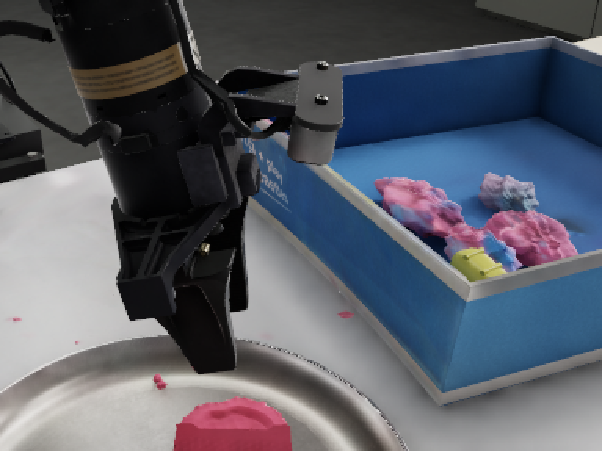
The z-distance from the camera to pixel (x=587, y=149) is 865mm.
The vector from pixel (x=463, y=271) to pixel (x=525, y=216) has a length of 118mm.
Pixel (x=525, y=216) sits 666mm from the camera.
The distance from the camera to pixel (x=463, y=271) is 577mm.
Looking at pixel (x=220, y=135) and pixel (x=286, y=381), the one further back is pixel (x=286, y=381).
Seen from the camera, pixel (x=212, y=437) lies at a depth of 457mm.
